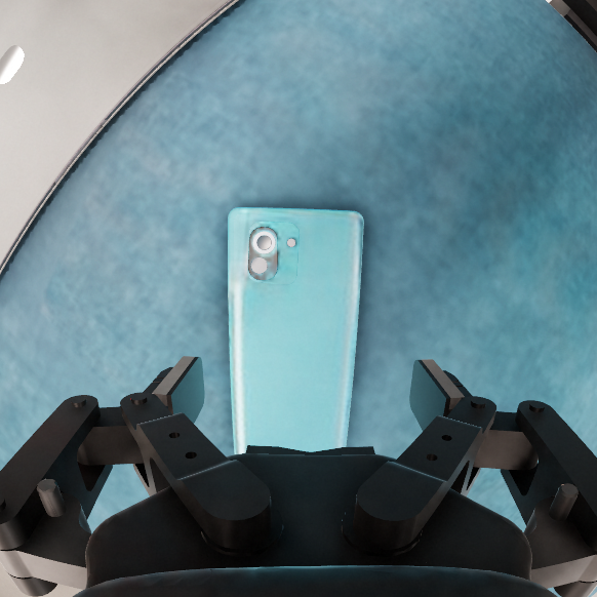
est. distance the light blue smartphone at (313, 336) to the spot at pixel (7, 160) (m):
0.237
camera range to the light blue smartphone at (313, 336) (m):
0.211
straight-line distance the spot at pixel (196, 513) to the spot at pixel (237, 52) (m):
0.228
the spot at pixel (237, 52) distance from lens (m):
0.188
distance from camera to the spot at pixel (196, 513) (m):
0.057
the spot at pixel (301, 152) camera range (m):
0.200
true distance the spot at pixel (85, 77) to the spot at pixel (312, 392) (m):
0.242
